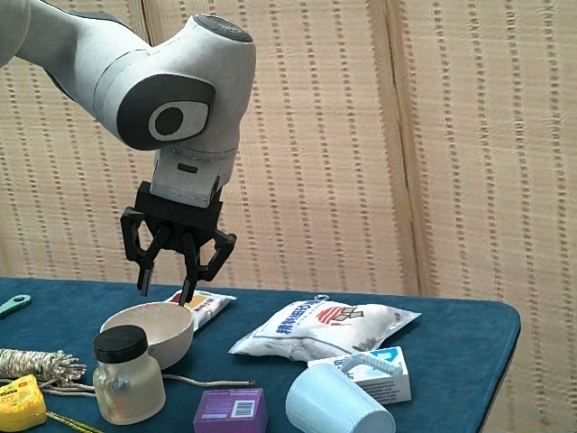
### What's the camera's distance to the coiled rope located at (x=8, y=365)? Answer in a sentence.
The z-distance from the camera to the coiled rope located at (x=8, y=365) is 157 cm.

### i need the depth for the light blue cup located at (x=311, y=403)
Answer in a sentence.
The distance between the camera and the light blue cup located at (x=311, y=403) comes out to 131 cm.

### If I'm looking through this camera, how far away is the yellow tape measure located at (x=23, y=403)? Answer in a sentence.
The yellow tape measure located at (x=23, y=403) appears at a camera distance of 146 cm.

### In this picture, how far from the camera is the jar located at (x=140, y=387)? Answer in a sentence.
In this image, the depth of the jar located at (x=140, y=387) is roughly 143 cm.

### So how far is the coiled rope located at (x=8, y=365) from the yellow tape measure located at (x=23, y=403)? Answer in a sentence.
The direct distance between the coiled rope located at (x=8, y=365) and the yellow tape measure located at (x=23, y=403) works out to 13 cm.

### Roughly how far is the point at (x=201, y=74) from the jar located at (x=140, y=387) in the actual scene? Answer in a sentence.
The Euclidean distance from the point at (x=201, y=74) to the jar located at (x=140, y=387) measures 40 cm.

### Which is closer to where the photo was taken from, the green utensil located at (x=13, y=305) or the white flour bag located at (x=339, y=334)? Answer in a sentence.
Of the green utensil located at (x=13, y=305) and the white flour bag located at (x=339, y=334), the one in front from the camera's view is the white flour bag.

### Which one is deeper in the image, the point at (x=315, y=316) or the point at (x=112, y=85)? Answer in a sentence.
Comparing how far the point at (x=112, y=85) and the point at (x=315, y=316) are from the camera, the farther is the point at (x=315, y=316).

